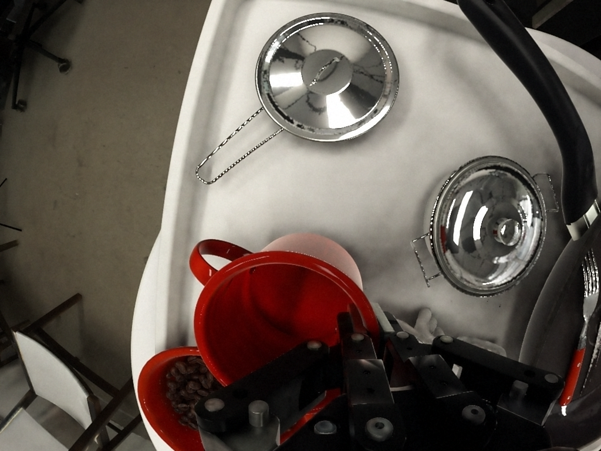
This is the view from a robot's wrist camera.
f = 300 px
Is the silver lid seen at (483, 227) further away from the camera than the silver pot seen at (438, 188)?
no
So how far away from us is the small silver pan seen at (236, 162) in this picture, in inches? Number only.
8.0
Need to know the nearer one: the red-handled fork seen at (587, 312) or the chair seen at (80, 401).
red-handled fork
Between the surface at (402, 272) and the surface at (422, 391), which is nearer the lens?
surface at (422, 391)
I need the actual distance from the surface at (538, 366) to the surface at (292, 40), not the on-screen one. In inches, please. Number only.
14.7
